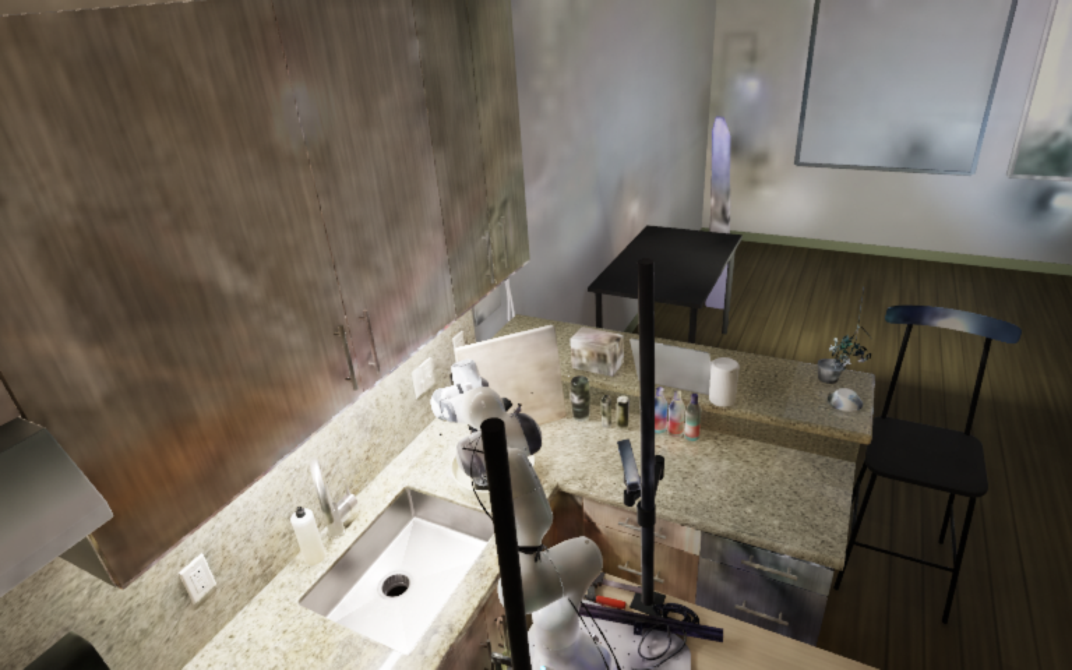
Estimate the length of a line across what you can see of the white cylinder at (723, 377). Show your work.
Real size ≈ 17.3 cm
Endpoints: (720, 405), (726, 357)
Size in pixels = √((726 − 720)² + (405 − 357)²) = 48 px
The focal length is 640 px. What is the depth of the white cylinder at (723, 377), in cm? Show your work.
Depth = focal length × real size ÷ size in pixels = 640 × 17.3 ÷ 48 = 230.7 cm
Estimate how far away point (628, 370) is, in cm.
252.3
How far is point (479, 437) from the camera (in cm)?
149.2
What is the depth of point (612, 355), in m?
2.44
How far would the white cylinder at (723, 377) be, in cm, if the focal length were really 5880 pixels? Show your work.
Depth = focal length × real size ÷ size in pixels = 5880 × 17.3 ÷ 48 = 2119.2 cm
